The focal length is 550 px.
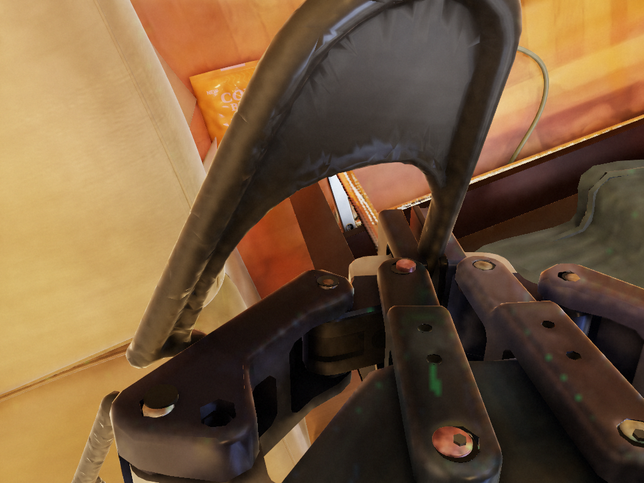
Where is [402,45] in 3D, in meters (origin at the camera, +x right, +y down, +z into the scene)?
(0.012, -0.029, 0.081)

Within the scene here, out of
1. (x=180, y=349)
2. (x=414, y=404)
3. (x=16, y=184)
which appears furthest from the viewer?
(x=16, y=184)

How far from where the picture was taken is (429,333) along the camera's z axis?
0.10m

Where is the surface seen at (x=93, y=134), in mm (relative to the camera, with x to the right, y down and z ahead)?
(-181, -84, 437)

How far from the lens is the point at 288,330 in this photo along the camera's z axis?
0.352ft

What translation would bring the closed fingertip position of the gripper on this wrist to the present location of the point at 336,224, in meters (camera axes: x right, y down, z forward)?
(-0.007, -0.021, 0.562)

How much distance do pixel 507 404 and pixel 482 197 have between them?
788 mm

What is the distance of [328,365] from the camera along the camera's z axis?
124 mm

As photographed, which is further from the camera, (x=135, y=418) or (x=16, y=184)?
(x=16, y=184)

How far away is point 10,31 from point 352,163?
1.275ft

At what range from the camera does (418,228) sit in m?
0.16

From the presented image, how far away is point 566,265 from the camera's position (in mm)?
128

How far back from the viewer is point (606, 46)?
1000mm

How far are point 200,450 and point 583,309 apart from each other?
0.08 metres

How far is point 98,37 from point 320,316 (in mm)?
378

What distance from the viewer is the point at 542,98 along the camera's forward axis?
1.02m

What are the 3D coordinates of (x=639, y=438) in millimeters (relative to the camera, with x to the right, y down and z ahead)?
(43, 26, 74)

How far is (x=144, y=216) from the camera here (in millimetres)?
481

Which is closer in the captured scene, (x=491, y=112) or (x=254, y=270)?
(x=491, y=112)

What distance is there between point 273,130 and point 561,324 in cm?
6.1

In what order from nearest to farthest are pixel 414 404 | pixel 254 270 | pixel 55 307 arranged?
1. pixel 414 404
2. pixel 55 307
3. pixel 254 270

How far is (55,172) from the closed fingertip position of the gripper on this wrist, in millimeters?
367

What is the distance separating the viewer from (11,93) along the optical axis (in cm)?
40.7

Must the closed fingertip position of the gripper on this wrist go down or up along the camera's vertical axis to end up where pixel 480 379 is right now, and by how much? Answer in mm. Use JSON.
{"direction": "down", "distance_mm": 25}

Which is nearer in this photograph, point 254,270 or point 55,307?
point 55,307

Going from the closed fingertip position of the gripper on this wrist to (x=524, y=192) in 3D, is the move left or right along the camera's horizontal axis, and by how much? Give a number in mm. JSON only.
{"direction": "right", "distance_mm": 286}

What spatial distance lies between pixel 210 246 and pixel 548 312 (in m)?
0.06
